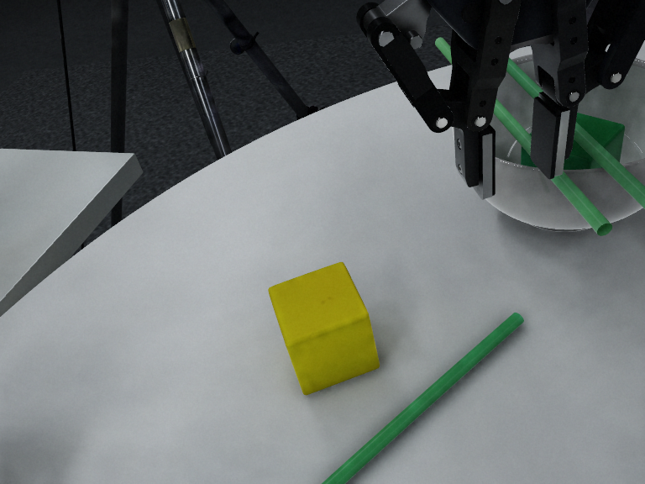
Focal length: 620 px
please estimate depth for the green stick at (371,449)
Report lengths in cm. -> Approx. 33.1 centimeters
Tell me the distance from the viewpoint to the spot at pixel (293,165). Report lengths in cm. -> Approx. 56.3 centimeters
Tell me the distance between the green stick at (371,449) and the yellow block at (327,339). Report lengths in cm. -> Approx. 6.3 centimeters
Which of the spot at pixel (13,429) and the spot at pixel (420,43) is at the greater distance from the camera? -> The spot at pixel (13,429)
